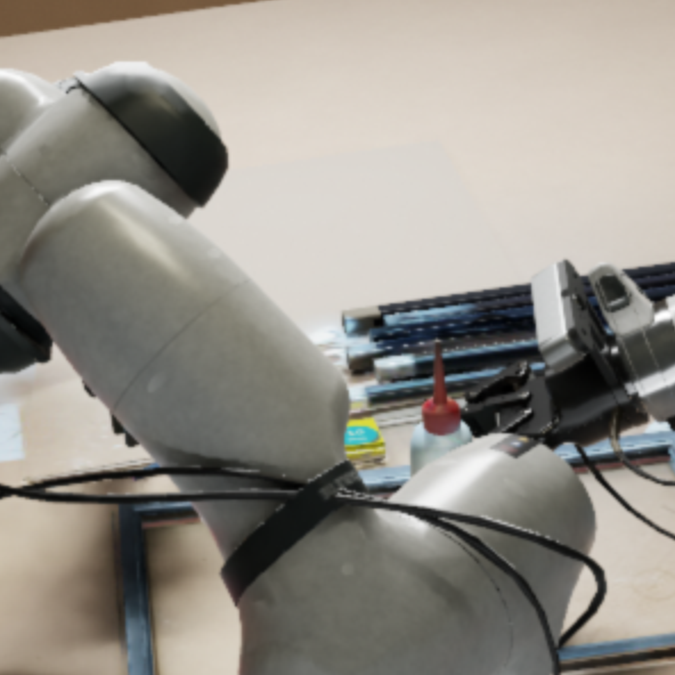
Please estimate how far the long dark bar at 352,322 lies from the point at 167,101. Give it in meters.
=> Roughly 0.9 metres.
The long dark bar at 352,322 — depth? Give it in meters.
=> Roughly 2.0 metres.
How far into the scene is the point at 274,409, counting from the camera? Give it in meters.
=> Roughly 1.0 metres.
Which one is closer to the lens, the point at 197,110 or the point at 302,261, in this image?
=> The point at 197,110.
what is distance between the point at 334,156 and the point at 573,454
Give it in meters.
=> Roughly 0.7 metres.
